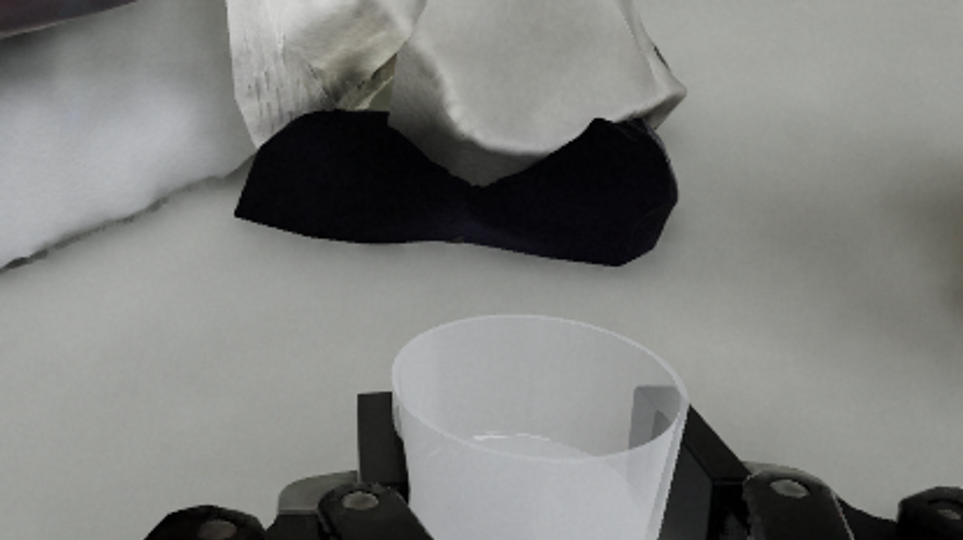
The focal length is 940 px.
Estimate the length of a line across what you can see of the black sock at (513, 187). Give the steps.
Physical size ≈ 14.7 cm
Edge pixels: (246, 179), (677, 192)
Size in the image = √((677 − 246)² + (192 − 179)²) = 431 px
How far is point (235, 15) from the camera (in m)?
0.30
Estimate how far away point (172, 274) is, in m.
0.33
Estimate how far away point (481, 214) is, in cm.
31.2
